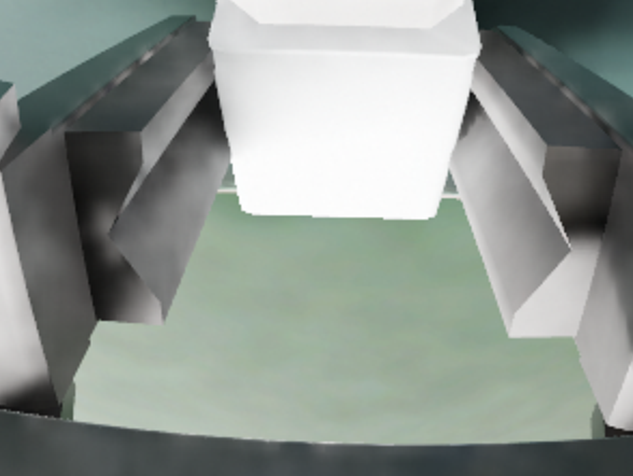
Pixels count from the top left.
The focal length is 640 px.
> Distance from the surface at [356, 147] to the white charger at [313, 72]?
I get 1.8 cm.
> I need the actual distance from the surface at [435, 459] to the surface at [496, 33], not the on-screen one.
About 9.1 cm, straight-line.
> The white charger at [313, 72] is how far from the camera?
The white charger at [313, 72] sits about 8.4 cm away.
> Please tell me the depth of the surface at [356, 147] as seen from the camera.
I'd estimate 9.9 cm.
